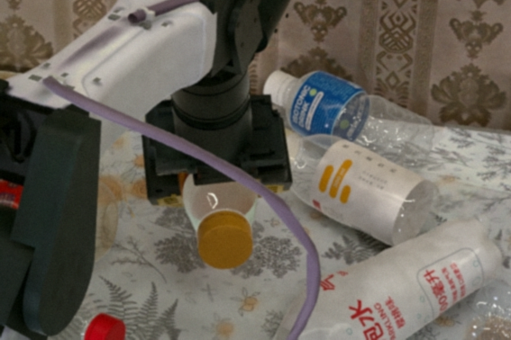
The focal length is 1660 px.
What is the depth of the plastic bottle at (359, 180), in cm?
140.1
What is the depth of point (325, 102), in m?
1.464
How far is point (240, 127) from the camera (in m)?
1.209
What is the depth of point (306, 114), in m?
1.470
